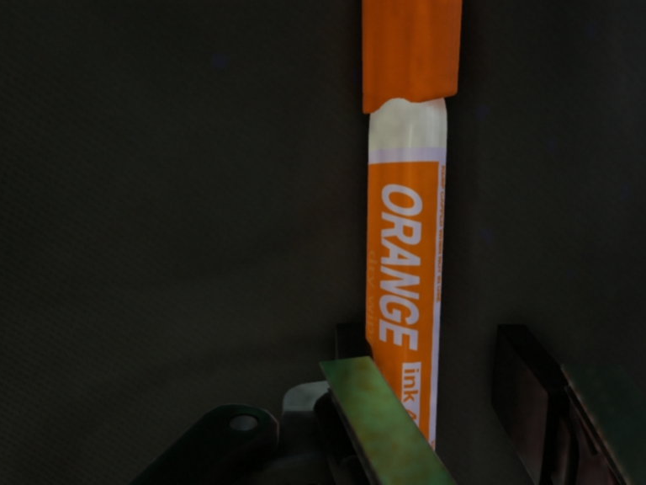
Please report the distance between the lens and the orange marker @ (397,349). 14.8 centimetres.
From the camera, how far is the surface at (524,422)? 14.7 centimetres.
Okay, how far behind the surface at (437,234) does the surface at (37,422) sit? 2.8 centimetres.
